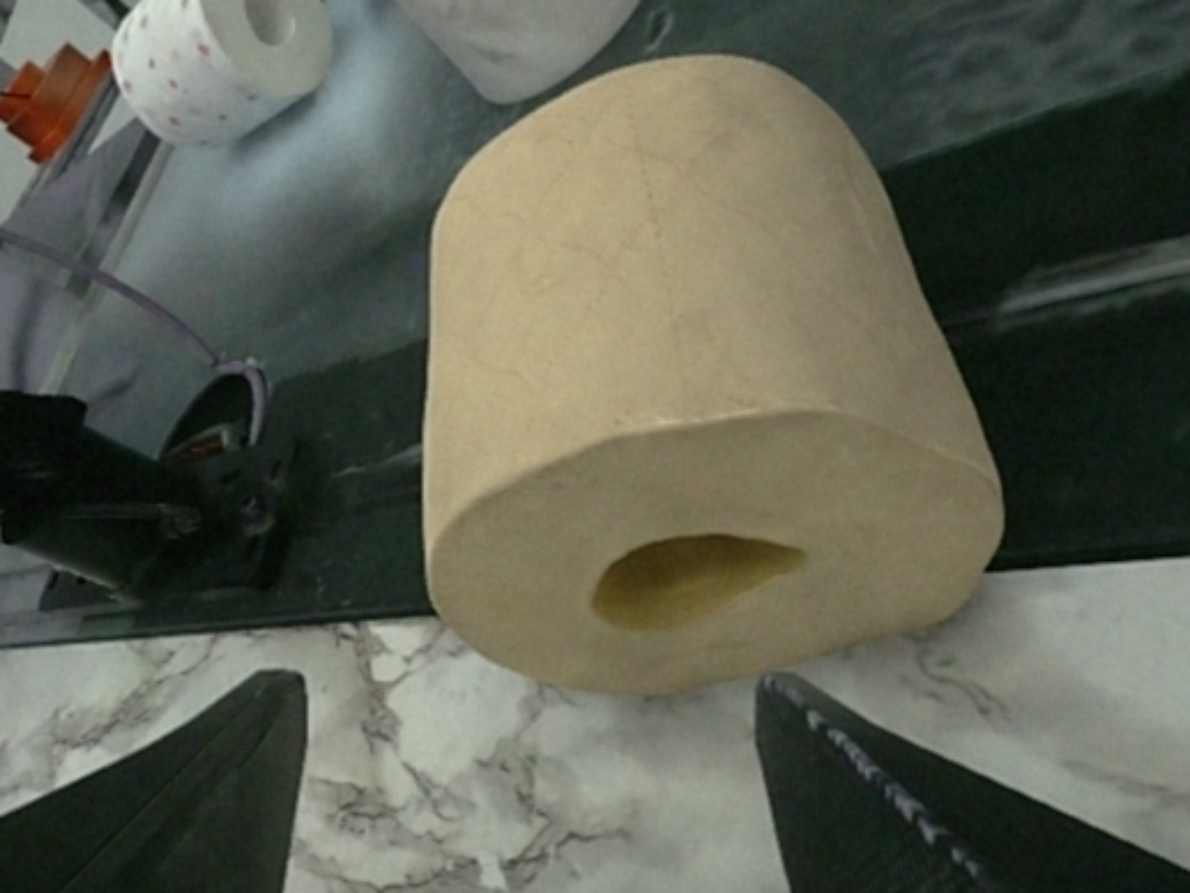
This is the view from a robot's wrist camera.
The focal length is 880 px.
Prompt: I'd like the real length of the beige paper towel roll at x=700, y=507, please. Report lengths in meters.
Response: About 0.144m, I think.

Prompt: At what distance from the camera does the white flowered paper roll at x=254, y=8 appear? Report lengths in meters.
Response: Close to 0.623m.

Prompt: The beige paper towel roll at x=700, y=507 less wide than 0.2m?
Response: Yes.

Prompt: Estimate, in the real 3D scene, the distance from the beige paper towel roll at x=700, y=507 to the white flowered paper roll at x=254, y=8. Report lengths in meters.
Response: Roughly 0.593m in a straight line.

